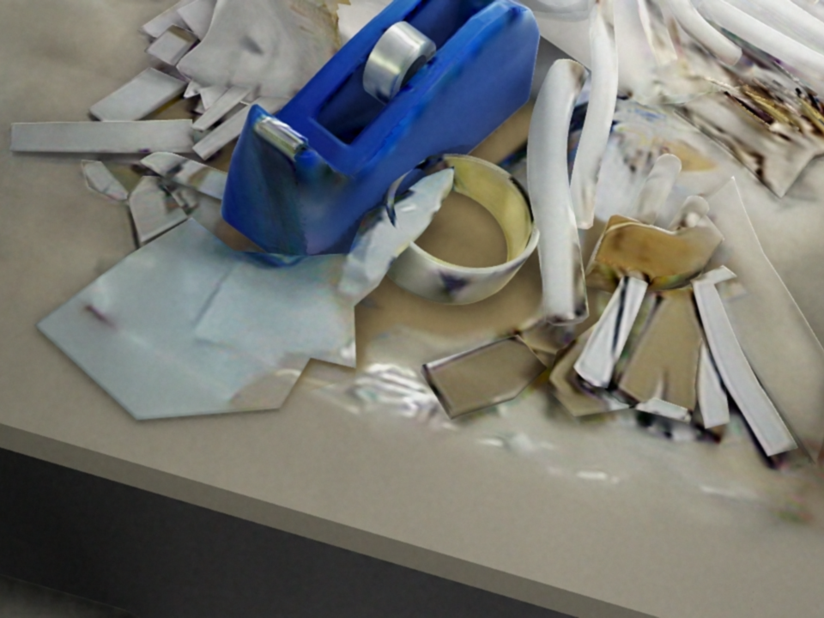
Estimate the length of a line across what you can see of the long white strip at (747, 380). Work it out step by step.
True span ≈ 12.2 cm
Opposite edges: (709, 272), (774, 454)
Apparent span = sqrt((774 - 709)^2 + (454 - 272)^2) = 193 px
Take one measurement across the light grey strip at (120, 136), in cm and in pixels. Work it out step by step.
True span ≈ 10.9 cm
Opposite edges: (10, 139), (193, 135)
Apparent span = sqrt((193 - 10)^2 + (139 - 135)^2) = 183 px
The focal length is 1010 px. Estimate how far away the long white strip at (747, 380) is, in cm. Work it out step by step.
Depth = focal length * true span / apparent span = 1010 * 12.2 / 193 = 63.8 cm
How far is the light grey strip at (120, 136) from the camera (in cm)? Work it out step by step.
Depth = focal length * true span / apparent span = 1010 * 10.9 / 183 = 60.2 cm
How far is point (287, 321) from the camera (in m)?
0.579
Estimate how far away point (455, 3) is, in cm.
65.5
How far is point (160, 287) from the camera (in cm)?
58.3
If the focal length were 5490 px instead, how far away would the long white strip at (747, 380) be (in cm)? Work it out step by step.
Depth = focal length * true span / apparent span = 5490 * 12.2 / 193 = 347.0 cm
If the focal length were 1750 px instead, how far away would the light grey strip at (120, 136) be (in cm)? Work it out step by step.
Depth = focal length * true span / apparent span = 1750 * 10.9 / 183 = 104.2 cm
